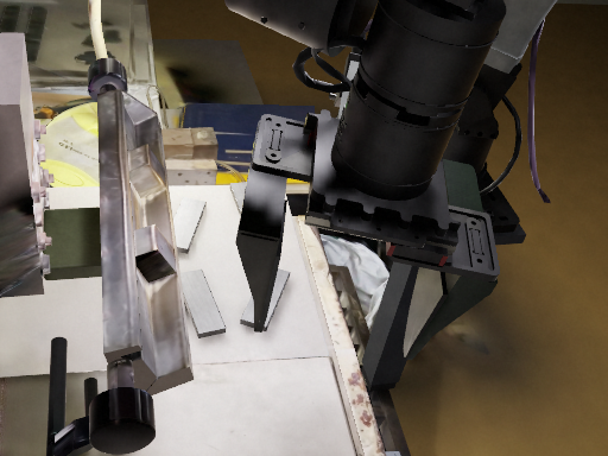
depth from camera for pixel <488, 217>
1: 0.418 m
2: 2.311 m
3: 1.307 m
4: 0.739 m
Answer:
1: 0.418 m
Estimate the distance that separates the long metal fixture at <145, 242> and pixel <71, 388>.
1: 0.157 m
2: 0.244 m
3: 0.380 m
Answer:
1: 0.157 m
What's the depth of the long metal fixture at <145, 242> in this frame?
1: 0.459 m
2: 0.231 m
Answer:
1: 0.459 m
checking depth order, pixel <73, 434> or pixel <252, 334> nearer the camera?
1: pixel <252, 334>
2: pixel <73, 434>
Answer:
2: pixel <73, 434>
